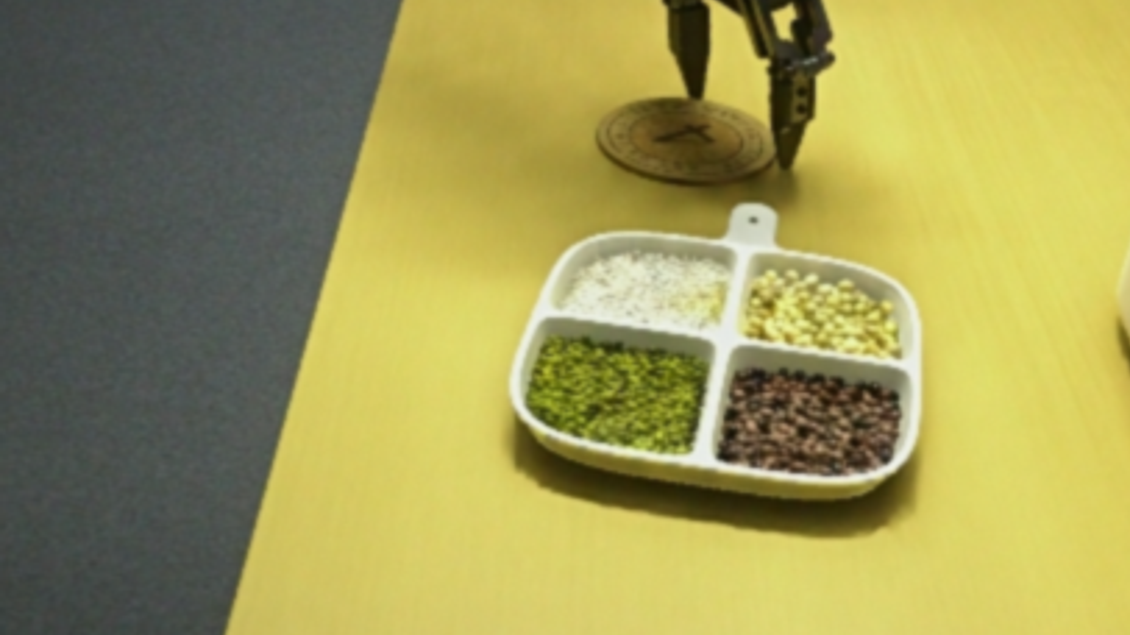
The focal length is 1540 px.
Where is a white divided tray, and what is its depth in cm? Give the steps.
Pixel: (725, 346)
Endpoints: (531, 315), (920, 373)
Size in the image = sqrt((920 - 531)^2 + (373 - 315)^2) = 393 px
Physical size: about 16.7 cm
Distance from the camera = focal length * physical size / size in the image = 1540 * 16.7 / 393 = 65.4 cm
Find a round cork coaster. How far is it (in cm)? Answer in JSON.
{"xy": [633, 137], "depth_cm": 83.9}
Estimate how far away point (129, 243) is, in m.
2.095
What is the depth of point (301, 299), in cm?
202.1
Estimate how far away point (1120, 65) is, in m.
1.007
